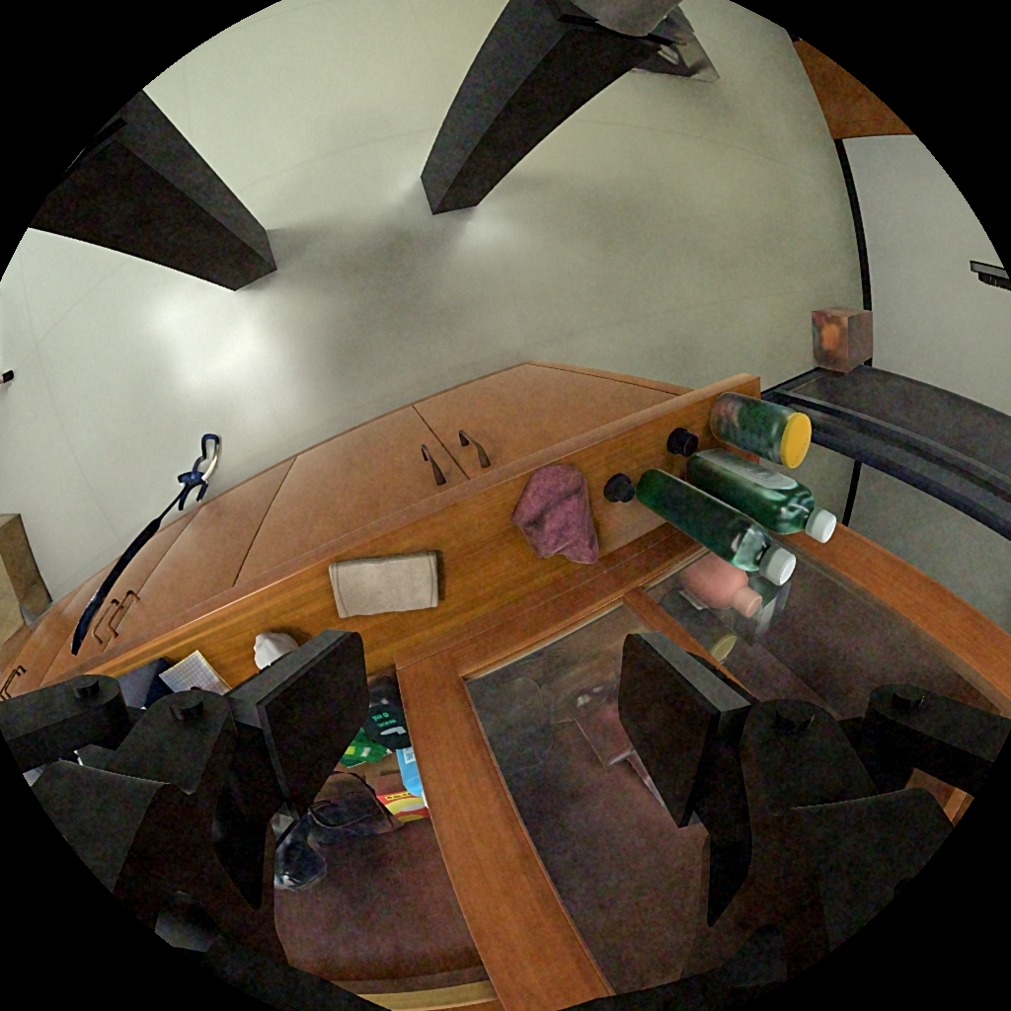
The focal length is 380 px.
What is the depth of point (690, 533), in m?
0.343
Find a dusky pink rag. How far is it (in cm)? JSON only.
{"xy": [553, 511], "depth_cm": 36.9}
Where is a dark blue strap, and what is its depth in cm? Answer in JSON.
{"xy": [137, 544], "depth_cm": 59.2}
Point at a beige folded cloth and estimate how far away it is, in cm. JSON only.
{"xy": [386, 587], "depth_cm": 34.6}
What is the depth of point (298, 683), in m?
0.047
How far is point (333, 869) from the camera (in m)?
0.373
